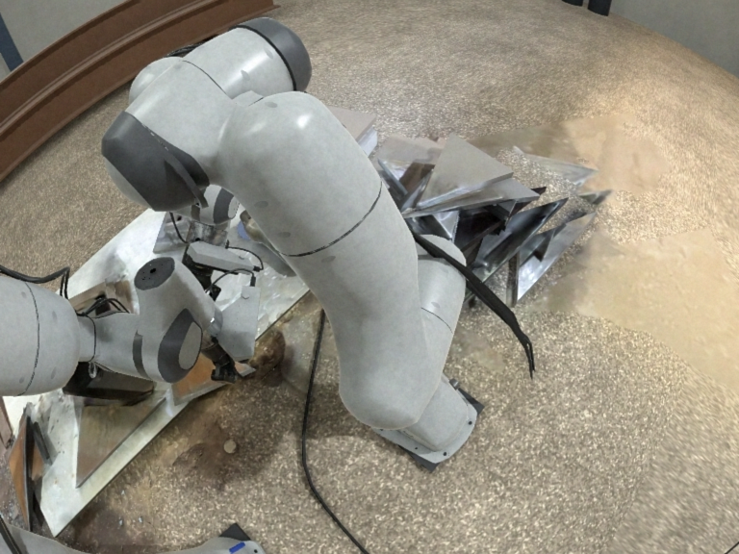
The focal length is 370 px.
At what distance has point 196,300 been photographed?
51.0 centimetres

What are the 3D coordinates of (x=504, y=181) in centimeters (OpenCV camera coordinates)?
(31.7, -22.5, 80.4)

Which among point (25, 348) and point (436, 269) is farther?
point (436, 269)

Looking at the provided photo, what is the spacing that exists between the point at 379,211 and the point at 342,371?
0.595ft

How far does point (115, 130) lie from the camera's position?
8.82 inches

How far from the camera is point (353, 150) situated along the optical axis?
0.864ft

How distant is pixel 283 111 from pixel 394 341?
22.2 centimetres

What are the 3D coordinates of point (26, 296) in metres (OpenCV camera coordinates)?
(-0.295, 0.017, 0.219)

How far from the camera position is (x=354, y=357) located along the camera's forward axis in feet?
1.167

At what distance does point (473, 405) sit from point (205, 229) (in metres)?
0.649

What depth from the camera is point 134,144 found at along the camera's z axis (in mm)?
224

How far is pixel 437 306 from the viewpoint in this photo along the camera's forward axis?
400mm

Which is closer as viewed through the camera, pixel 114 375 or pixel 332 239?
pixel 332 239

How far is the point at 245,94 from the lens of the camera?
0.257 meters

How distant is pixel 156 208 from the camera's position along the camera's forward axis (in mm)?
268

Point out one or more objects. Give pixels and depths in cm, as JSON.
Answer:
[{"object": "grey brown triangular plate", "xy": [97, 445], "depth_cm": 65.2}, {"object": "orange triangular plate", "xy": [16, 452], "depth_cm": 60.0}]

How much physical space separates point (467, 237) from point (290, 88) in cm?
56.7
